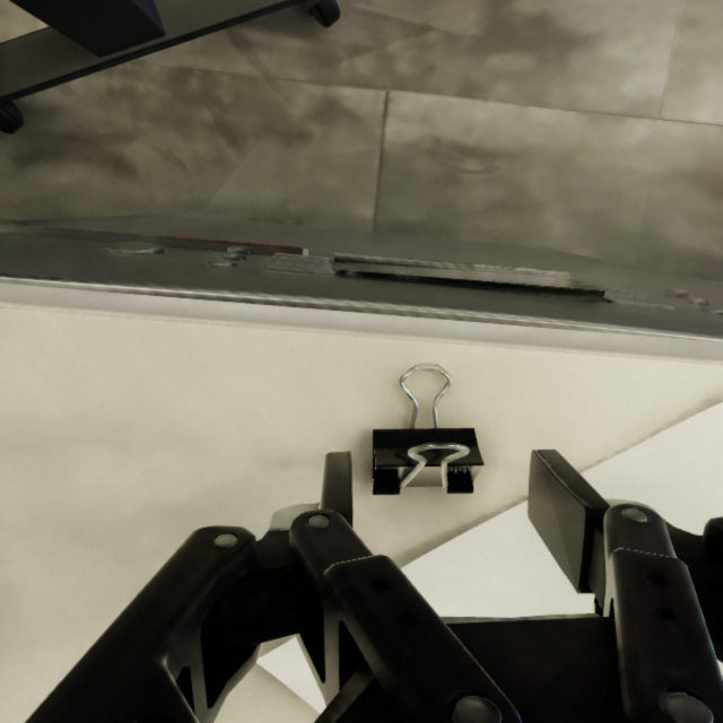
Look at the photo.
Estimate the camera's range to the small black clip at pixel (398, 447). 180 millimetres
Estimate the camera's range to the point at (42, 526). 193 millimetres
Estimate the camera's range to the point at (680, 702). 71 millimetres
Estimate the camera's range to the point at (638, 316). 243 millimetres
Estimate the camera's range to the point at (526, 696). 81 millimetres
